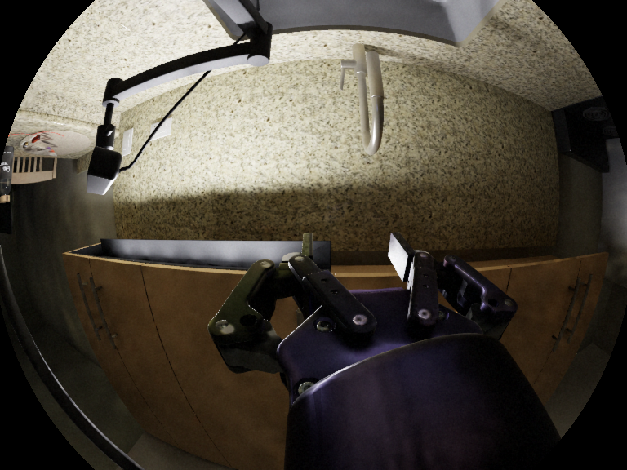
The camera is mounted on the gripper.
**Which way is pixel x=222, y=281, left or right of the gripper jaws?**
Left.

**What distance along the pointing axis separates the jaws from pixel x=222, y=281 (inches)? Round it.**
6 inches.

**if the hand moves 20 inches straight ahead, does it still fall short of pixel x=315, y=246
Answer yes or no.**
No.

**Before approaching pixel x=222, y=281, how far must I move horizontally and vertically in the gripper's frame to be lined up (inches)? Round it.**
Left by 7 inches, down by 6 inches.

